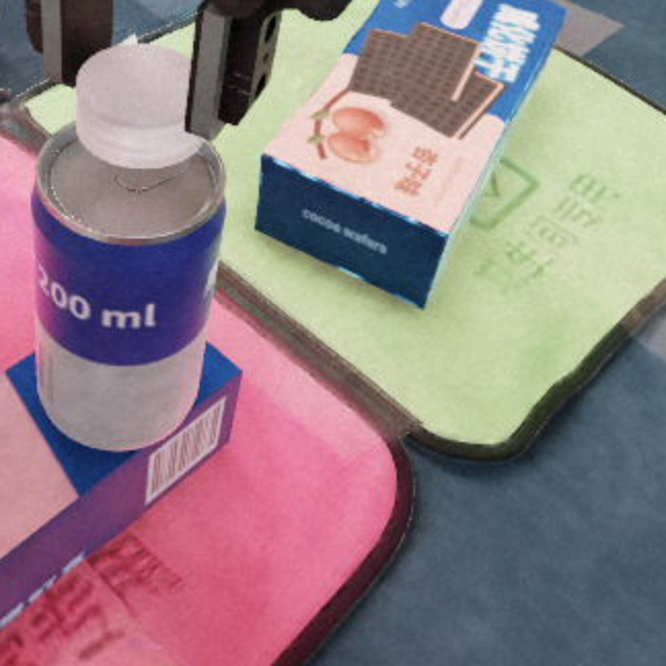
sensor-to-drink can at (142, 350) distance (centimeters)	28.7
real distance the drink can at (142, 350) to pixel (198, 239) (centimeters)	4.1
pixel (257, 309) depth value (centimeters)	44.4
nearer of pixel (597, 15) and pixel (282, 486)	pixel (282, 486)
